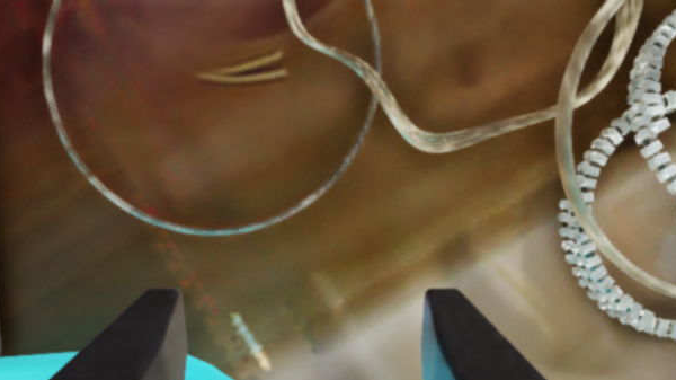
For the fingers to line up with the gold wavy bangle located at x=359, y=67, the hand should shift 1.1 centimetres to the right.
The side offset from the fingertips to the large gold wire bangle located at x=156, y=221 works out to 4.3 centimetres to the left.
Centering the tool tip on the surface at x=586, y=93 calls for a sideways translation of 6.7 centimetres to the right.
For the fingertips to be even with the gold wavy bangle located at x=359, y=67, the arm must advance 11.8 centimetres.
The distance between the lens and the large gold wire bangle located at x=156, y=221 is 26.1 centimetres.
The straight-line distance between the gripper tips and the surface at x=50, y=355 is 5.3 centimetres.
